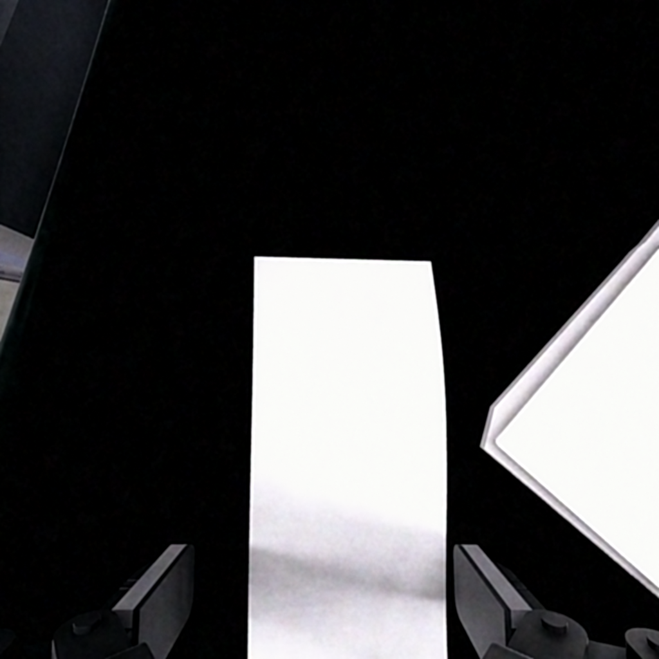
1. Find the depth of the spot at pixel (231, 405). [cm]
13.8 cm from the camera.
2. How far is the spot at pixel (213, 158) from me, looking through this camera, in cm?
Estimated at 14.8 cm.
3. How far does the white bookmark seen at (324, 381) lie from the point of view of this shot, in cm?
13.6 cm, roughly.
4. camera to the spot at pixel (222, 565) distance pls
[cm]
About 13.2 cm.
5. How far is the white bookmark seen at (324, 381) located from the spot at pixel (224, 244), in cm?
Roughly 6.3 cm.
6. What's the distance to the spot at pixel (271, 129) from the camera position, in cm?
It's roughly 14.9 cm from the lens.
